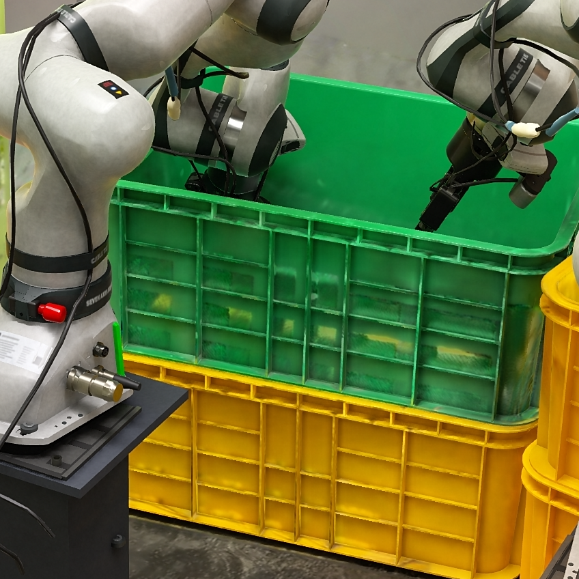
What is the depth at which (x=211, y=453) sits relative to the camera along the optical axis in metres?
2.802

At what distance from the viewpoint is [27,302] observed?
7.360ft

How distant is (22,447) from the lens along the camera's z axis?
2241mm

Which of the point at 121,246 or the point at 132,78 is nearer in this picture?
the point at 132,78

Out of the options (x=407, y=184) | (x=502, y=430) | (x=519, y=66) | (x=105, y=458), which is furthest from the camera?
(x=407, y=184)

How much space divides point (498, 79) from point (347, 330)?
0.401m

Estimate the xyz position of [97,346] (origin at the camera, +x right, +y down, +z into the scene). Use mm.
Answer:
(-212, 63, 2286)

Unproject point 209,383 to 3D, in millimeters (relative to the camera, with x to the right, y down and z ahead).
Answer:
(-107, 125, 2744)

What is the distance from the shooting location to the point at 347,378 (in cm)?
269.8

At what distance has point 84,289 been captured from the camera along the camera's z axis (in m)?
2.245

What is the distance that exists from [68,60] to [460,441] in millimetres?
786

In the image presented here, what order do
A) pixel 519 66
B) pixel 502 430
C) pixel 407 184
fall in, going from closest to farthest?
pixel 519 66
pixel 502 430
pixel 407 184

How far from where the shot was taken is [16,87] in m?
2.171

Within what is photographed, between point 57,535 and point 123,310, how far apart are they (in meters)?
0.485

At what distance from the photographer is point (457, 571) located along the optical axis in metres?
2.767

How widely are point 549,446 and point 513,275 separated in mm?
216

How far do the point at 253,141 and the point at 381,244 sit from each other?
25.2 centimetres

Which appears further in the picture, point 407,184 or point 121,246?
point 407,184

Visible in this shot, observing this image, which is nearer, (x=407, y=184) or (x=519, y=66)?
(x=519, y=66)

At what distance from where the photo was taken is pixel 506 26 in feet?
7.735

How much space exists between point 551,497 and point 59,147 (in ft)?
2.598

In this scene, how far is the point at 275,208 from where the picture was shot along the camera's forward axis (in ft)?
8.509

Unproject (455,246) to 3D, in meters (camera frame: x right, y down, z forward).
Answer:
(0.205, -0.054, 2.550)
